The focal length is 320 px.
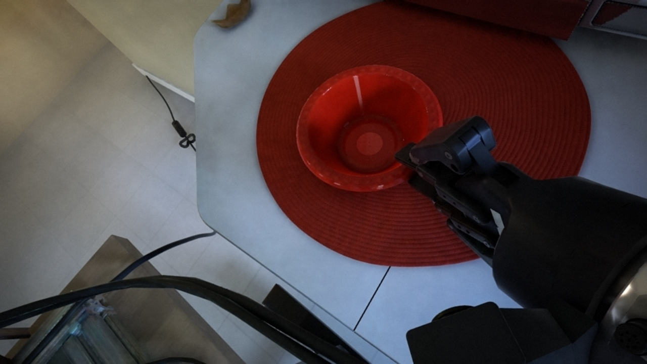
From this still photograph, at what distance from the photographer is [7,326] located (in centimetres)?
126.4

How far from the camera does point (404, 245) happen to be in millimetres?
319

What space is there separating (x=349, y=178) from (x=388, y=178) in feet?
0.12

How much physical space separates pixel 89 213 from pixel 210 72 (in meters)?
1.27

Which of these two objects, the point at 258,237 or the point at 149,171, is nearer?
the point at 258,237

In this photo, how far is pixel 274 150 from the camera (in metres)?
0.40

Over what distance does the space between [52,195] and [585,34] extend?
75.86 inches

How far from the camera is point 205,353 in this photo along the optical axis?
32.0 centimetres

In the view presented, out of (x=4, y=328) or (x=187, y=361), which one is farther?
(x=4, y=328)

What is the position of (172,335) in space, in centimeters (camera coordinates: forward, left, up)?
(33.5, 15.8, -16.1)

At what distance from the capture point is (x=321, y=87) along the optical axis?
0.35 meters

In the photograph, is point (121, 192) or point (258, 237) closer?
point (258, 237)

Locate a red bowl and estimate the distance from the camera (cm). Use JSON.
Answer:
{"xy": [382, 112], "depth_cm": 37.7}

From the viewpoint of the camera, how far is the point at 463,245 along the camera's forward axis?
306mm

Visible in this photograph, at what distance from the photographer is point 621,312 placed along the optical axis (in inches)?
4.43

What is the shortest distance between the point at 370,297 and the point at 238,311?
211 millimetres

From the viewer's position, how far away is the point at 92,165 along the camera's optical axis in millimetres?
1494

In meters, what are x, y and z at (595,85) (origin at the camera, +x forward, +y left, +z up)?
(0.341, -0.290, 0.103)
